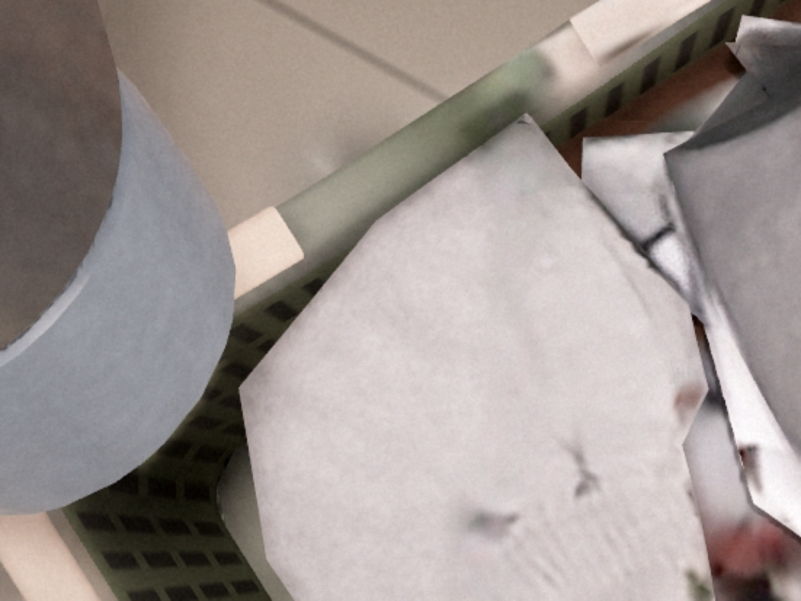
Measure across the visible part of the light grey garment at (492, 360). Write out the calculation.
Physical size ≈ 14.6 cm
Edges: (255, 367), (699, 355)
Size in pixels = √((699 − 255)² + (367 − 355)²) = 444 px
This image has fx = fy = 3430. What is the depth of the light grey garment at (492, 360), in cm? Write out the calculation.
Depth = focal length × physical size ÷ size in pixels = 3430 × 14.6 ÷ 444 = 112.8 cm
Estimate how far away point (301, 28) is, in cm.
206.4
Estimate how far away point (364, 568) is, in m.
1.102
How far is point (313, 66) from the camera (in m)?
2.062
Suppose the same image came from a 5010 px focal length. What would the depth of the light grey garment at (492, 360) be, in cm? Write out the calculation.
Depth = focal length × physical size ÷ size in pixels = 5010 × 14.6 ÷ 444 = 164.7 cm
